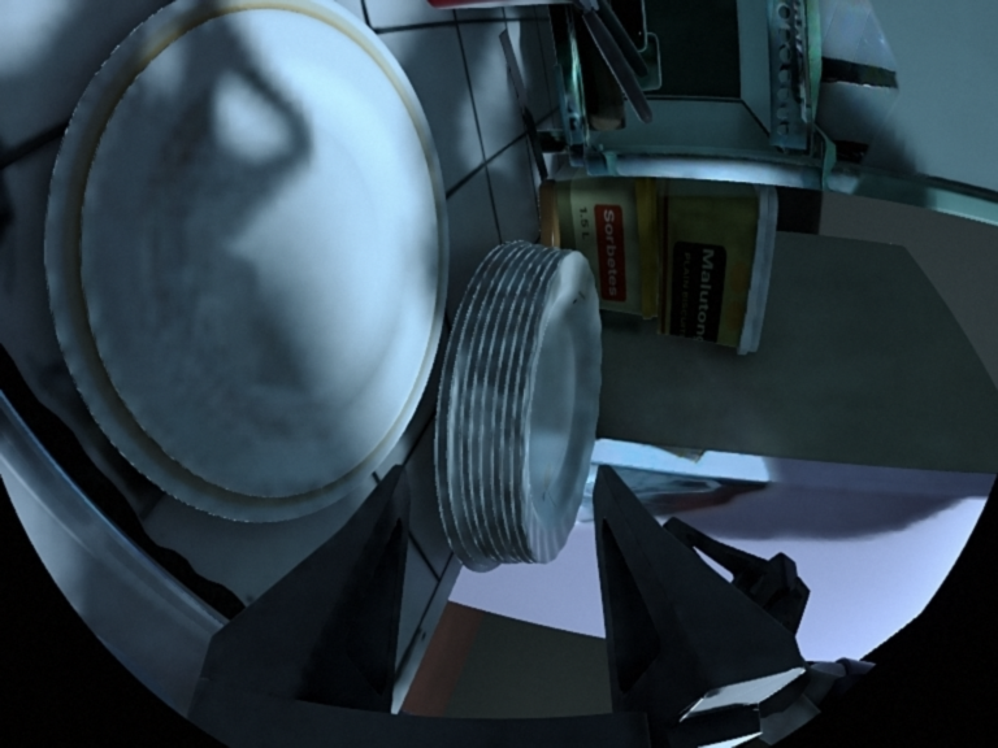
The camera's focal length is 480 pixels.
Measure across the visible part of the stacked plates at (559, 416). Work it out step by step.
Actual size ≈ 22.8 cm
Endpoints: (544, 564), (577, 250)
Size in the image = √((577 − 544)² + (564 − 250)²) = 316 px
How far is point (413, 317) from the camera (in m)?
0.23
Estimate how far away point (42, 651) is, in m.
0.01
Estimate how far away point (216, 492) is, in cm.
12.6
